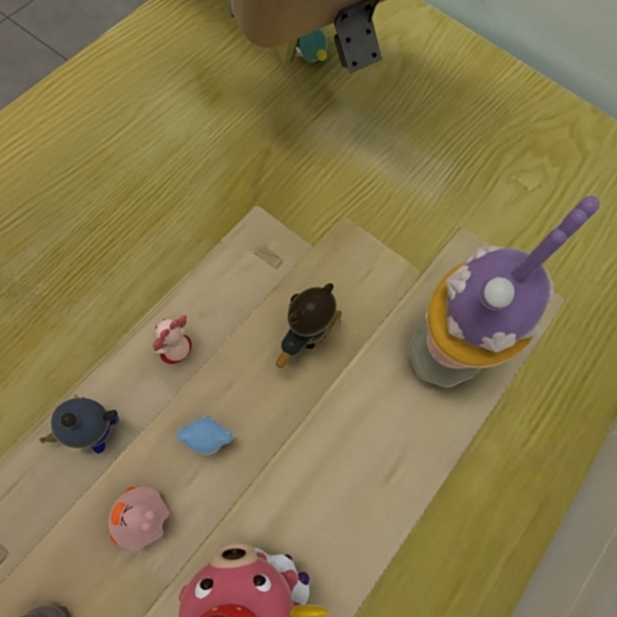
How far away from the viewer does the dark figurine at column 305, row 307 sit (m)?
0.256 meters.
From the camera's point of view, which is nearer: the small pink duck figurine at column 142, row 516 or the purple pink figurine at column 476, row 305?
The purple pink figurine.
Using depth, how far is the purple pink figurine at column 476, row 305 from the dark figurine at column 305, row 307 (m)?
0.097 meters.
Need depth of the light blue figurine at column 209, row 432 from the camera. Answer in m.
0.258 meters.
Say which is nearer to the lens: pixel column 221, row 317 or pixel column 462, row 191.
Pixel column 221, row 317.
